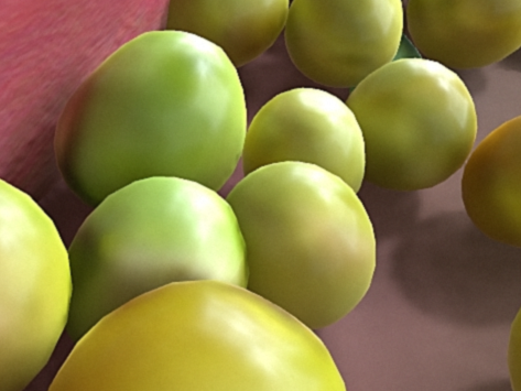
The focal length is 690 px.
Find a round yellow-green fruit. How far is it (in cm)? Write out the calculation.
Position in the image: (296, 232)
Endpoints: (286, 161), (326, 326)
Size in the image = sqrt((326 - 286)^2 + (326 - 161)^2) = 170 px
True size: about 3.3 cm
Distance from the camera = focal length * true size / size in the image = 690 * 3.3 / 170 = 13.4 cm
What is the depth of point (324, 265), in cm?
12.8
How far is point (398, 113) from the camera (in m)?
0.169
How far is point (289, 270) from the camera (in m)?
0.128
